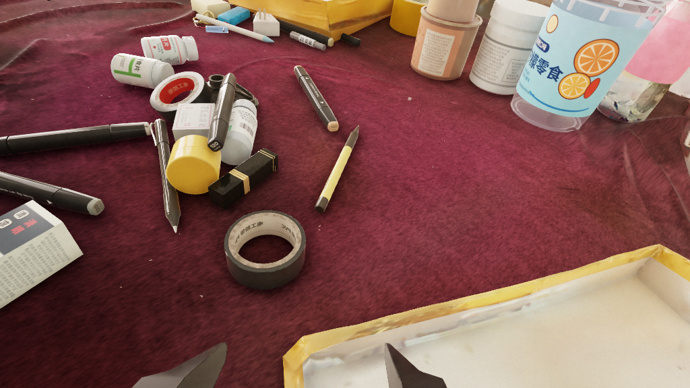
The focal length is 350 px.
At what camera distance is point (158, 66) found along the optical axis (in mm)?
404

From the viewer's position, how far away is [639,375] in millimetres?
228

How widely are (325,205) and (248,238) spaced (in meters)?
0.070

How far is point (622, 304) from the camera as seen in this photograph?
268 millimetres

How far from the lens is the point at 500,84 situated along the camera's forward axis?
50.8 cm

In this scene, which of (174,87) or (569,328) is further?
(174,87)

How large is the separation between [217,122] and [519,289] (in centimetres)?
27.0

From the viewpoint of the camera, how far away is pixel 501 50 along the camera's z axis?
48.2 cm

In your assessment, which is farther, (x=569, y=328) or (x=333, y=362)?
(x=569, y=328)

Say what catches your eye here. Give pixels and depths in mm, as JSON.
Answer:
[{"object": "tall clear jar", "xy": [575, 47], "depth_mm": 389}, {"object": "orange-brown container", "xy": [443, 46], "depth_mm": 499}]

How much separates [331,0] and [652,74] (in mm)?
450

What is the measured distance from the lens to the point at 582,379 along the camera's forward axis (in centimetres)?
22.2

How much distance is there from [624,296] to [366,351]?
0.694 feet

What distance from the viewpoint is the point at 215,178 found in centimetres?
29.8

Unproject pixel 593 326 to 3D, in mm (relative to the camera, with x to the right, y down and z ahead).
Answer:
(177, 94, 251)

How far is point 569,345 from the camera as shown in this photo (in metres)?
0.238

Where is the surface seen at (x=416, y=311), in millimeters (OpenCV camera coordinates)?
(42, 69, 207)
